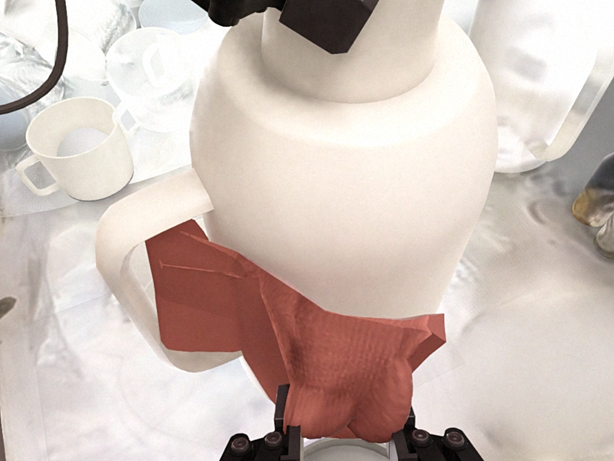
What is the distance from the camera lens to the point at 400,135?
0.15 meters

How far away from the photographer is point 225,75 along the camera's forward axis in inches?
6.41

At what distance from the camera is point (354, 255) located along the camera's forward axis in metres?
0.16

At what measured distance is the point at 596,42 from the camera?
426 millimetres

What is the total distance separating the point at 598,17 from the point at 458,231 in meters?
0.32

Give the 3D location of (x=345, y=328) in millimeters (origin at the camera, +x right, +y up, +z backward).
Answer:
(12, -31, -154)

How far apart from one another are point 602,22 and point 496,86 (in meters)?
0.10

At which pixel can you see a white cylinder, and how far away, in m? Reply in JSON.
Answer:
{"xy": [96, 172], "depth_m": 0.501}

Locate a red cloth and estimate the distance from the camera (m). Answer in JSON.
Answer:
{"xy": [350, 377], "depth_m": 0.157}

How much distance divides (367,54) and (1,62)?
540 millimetres

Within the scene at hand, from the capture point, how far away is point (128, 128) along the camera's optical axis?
0.57 meters

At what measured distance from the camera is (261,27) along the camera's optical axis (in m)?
0.18

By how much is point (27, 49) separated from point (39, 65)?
0.091 ft

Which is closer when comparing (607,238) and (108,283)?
(108,283)

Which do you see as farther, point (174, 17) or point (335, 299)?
point (174, 17)

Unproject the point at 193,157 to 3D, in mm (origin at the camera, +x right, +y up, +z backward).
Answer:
(-42, 27, -183)

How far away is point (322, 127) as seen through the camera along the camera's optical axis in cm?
14.8

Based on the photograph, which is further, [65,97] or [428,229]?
[65,97]

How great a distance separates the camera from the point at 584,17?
15.65 inches
